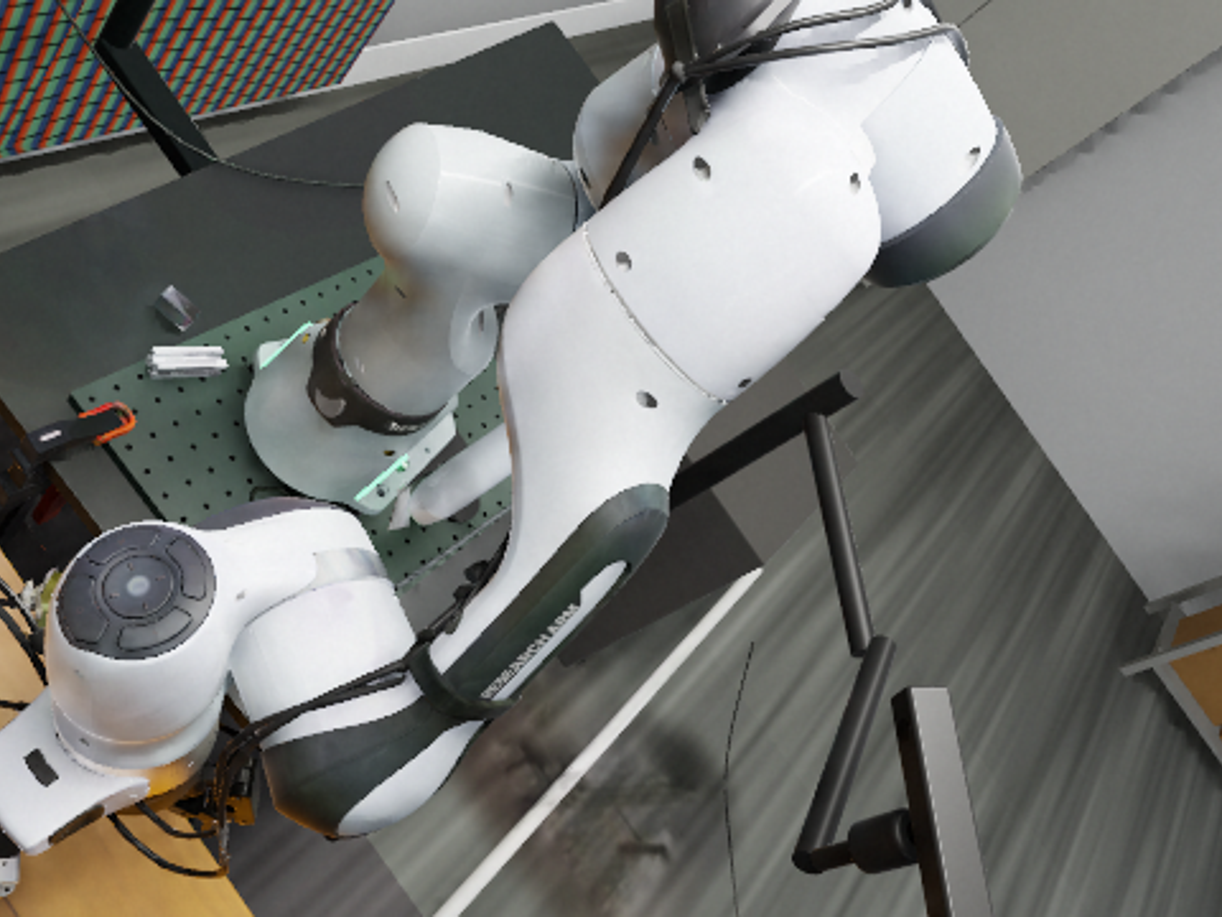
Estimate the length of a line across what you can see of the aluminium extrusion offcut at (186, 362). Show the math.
Real size ≈ 6.9 cm
Opposite edges: (145, 362), (225, 362)
Size in the image = 225 - 145 = 80 px
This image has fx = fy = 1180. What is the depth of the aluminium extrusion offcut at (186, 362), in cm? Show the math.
Depth = focal length * real size / size in the image = 1180 * 6.9 / 80 = 101.8 cm
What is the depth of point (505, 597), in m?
0.553
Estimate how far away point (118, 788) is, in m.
0.631
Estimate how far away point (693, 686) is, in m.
2.503
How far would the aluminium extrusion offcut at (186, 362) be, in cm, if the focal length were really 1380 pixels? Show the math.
Depth = focal length * real size / size in the image = 1380 * 6.9 / 80 = 119.0 cm
